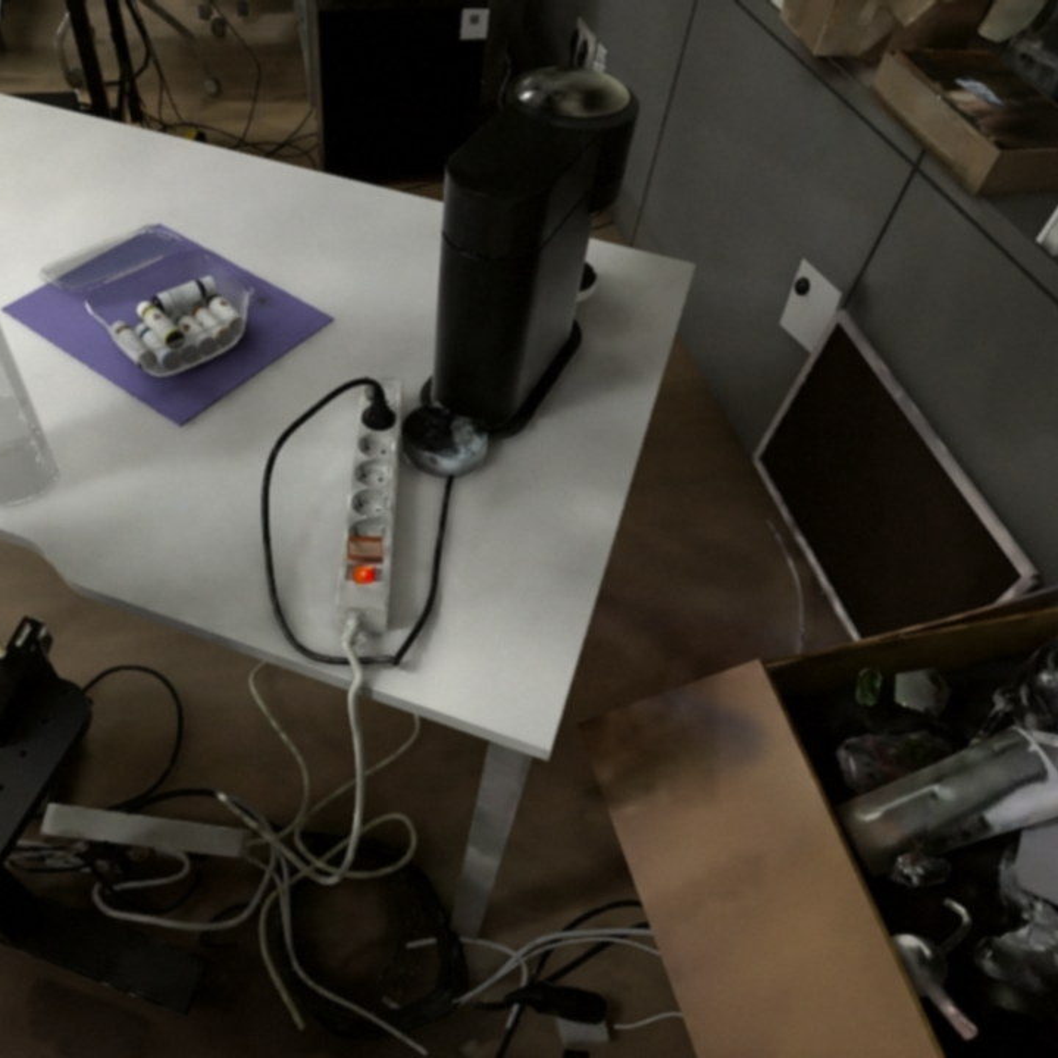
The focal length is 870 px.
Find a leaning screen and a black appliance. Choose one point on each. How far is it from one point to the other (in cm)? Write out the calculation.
Leaning screen: pixel (885, 485), depth ≈ 154.3 cm
Black appliance: pixel (497, 385), depth ≈ 94.3 cm
Offset across the image ≈ 72.8 cm
Depth offset = 154.3 - 94.3 = 60.0 cm
Distance = √(offset across the image² + depth offset²) = √(72.8² + 60.0²) = 94.3 cm
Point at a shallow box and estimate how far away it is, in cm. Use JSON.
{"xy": [972, 90], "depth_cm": 138.3}
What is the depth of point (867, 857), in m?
1.033
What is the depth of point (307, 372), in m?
1.055
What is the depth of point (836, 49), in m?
1.627
